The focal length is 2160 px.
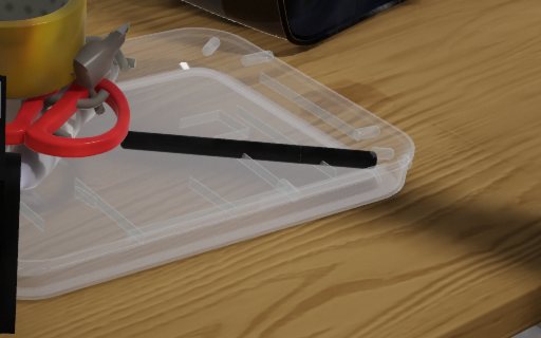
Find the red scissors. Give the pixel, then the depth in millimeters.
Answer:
[52,121], 1094 millimeters

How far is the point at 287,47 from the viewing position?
1.320 metres

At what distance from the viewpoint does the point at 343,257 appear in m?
1.089

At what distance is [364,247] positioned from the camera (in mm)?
1100

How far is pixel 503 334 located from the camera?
1.075m

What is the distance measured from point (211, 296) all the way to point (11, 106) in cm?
18.0

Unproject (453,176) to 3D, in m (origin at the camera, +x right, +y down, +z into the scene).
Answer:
(0.100, 0.004, 1.183)

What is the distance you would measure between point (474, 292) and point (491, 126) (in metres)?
0.198

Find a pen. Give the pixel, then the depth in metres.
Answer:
[160,142], 1.152 metres

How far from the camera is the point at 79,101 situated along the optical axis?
1.121 meters

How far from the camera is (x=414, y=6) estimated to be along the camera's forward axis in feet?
4.590

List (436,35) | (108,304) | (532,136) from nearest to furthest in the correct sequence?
(108,304), (532,136), (436,35)

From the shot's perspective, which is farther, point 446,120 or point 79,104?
point 446,120

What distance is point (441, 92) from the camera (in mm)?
1282

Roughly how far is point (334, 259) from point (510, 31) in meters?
0.343

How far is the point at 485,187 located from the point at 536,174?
3.7cm

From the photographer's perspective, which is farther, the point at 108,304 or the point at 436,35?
the point at 436,35

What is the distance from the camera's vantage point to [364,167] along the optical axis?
3.799ft

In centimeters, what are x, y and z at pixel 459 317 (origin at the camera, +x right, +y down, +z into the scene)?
(9.1, 7.2, 104.6)
